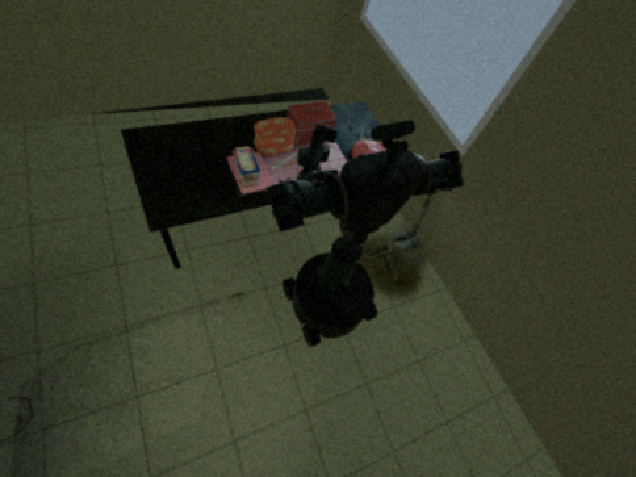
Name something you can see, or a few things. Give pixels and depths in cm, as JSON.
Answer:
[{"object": "orange bear bag", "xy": [273, 132], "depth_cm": 201.5}]

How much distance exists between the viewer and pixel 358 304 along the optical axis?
2116 millimetres

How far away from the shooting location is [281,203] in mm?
1207

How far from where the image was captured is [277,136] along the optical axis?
204.1 cm

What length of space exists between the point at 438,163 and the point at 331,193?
19.83 inches

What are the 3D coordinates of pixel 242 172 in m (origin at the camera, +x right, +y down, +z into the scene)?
(-0.364, -0.319, 1.800)

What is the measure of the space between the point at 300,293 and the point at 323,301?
14.5cm

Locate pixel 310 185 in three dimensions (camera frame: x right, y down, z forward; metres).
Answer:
(-0.028, -0.206, 1.417)

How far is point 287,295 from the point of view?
2.312 metres

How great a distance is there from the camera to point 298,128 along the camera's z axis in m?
1.915

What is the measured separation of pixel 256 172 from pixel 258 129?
0.899 ft

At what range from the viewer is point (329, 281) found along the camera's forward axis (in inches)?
78.85

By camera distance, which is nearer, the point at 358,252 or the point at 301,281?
the point at 358,252

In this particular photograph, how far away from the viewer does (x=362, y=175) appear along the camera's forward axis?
125.0 centimetres

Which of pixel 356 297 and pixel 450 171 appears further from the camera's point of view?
pixel 356 297

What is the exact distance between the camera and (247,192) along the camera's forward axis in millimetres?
1805

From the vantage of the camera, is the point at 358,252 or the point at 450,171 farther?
the point at 358,252

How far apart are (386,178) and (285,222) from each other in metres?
0.394
